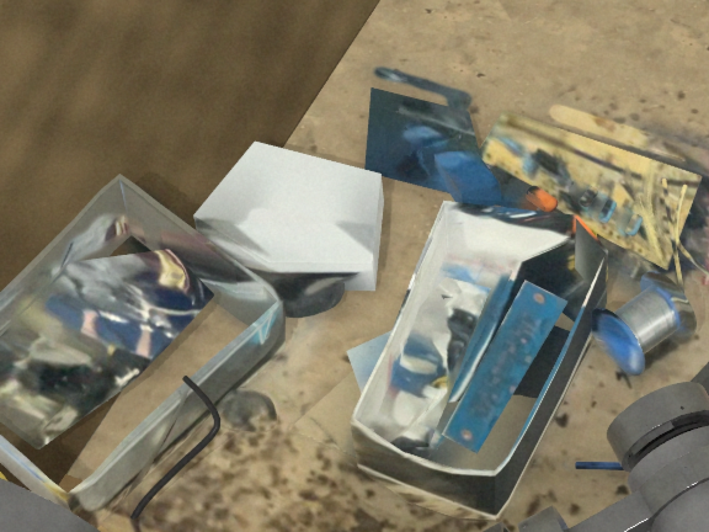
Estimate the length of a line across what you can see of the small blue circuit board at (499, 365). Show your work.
True span ≈ 2.9 cm
Endpoints: (483, 356), (522, 378)
Span in pixels = √((522 − 483)² + (378 − 356)²) = 45 px
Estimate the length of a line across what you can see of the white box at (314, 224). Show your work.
True span ≈ 12.8 cm
Endpoints: (208, 197), (380, 242)
Span in pixels = √((380 − 208)² + (242 − 197)²) = 178 px
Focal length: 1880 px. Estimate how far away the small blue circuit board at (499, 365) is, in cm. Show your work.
Depth = focal length × true span / span in pixels = 1880 × 2.9 / 45 = 121.2 cm
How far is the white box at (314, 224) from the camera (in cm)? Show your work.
Depth = focal length × true span / span in pixels = 1880 × 12.8 / 178 = 135.2 cm
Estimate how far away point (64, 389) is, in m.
1.21
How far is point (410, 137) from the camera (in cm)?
135.5
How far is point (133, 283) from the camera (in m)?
1.26
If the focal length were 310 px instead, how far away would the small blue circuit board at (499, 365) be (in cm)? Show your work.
Depth = focal length × true span / span in pixels = 310 × 2.9 / 45 = 20.0 cm
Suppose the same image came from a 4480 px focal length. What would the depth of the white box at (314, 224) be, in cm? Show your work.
Depth = focal length × true span / span in pixels = 4480 × 12.8 / 178 = 322.2 cm
